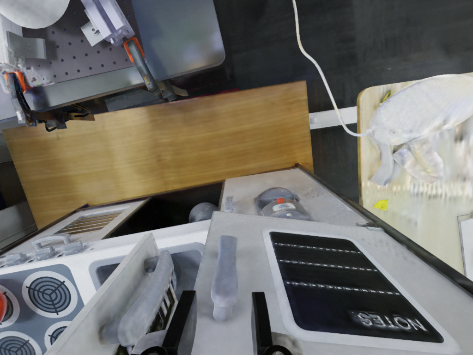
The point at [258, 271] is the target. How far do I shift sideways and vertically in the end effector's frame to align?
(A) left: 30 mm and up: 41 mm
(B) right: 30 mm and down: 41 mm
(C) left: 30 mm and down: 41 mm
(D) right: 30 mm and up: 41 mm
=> (B) right: 30 mm and down: 41 mm
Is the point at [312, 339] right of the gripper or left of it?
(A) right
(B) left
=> (A) right
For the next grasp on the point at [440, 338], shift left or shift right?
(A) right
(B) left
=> (A) right
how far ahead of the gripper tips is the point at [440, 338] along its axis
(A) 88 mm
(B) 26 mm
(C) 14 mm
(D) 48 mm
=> (D) 48 mm
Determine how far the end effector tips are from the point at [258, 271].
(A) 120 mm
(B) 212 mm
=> (A) 120 mm
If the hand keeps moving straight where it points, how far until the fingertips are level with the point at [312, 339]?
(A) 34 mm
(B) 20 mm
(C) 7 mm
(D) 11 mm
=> (A) 34 mm
